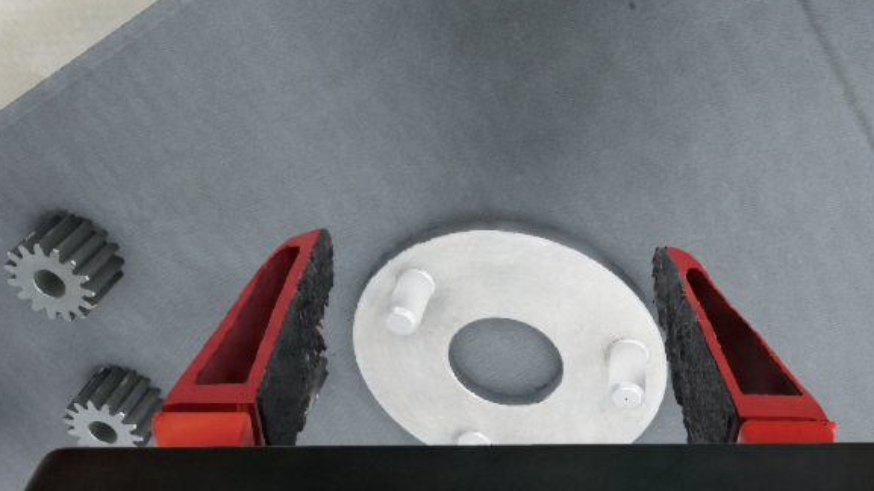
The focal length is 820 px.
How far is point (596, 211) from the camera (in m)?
0.317
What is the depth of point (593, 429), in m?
0.365
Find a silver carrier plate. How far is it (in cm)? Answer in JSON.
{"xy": [423, 387], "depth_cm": 37.2}
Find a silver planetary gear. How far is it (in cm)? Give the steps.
Location: (84, 261)
Edge pixels: (31, 300), (101, 230)
Size in pixels = √((101 - 31)² + (300 - 230)²) = 99 px
Physical size ≈ 4.3 cm
Depth = focal length × physical size / size in pixels = 820 × 4.3 / 99 = 35.6 cm
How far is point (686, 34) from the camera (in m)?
0.275
